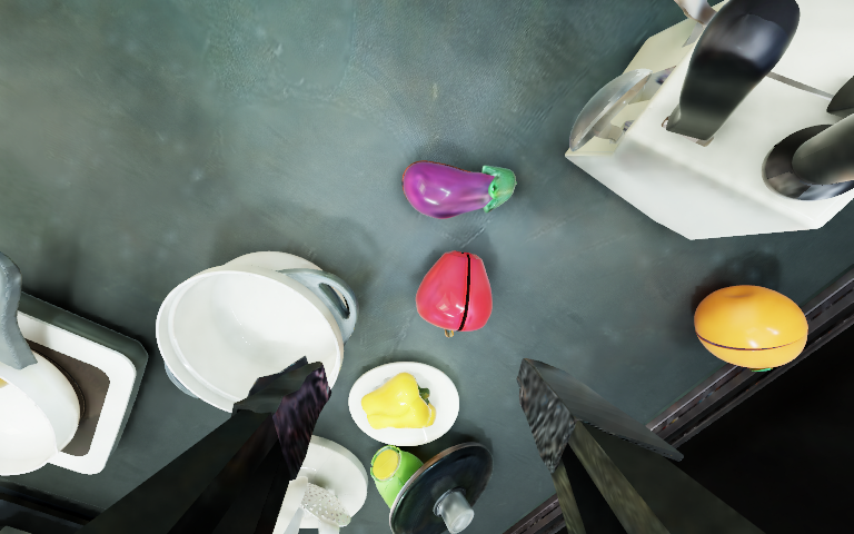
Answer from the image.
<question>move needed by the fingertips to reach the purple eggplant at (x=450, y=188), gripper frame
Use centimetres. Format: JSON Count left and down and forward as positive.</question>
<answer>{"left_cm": -1.5, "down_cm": -4.2, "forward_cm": 10.9}</answer>
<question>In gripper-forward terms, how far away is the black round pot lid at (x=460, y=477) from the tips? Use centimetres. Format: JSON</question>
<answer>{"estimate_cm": 11.1}</answer>
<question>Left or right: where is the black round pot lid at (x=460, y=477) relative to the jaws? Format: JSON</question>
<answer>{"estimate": "right"}</answer>
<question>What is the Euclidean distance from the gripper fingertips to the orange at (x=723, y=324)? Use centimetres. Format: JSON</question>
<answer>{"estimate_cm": 23.8}</answer>
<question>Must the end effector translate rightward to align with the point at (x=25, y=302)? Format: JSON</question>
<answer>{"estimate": false}</answer>
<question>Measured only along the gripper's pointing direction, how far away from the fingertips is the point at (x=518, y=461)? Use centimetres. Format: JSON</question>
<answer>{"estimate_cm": 14.3}</answer>
